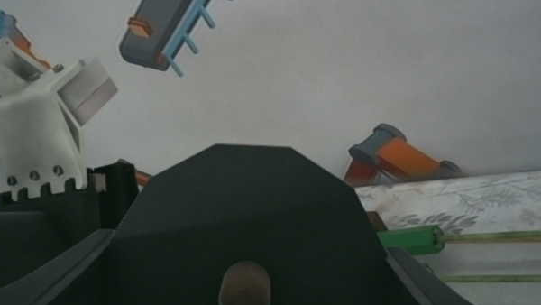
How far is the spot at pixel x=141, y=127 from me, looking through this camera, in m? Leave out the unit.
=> 0.737
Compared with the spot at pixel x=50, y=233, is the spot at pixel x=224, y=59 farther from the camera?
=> Yes
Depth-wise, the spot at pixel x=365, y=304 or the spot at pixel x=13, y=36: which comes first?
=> spot at pixel x=365, y=304
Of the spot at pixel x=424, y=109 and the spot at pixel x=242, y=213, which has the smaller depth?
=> spot at pixel x=242, y=213
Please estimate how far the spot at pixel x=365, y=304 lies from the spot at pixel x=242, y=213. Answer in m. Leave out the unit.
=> 0.032
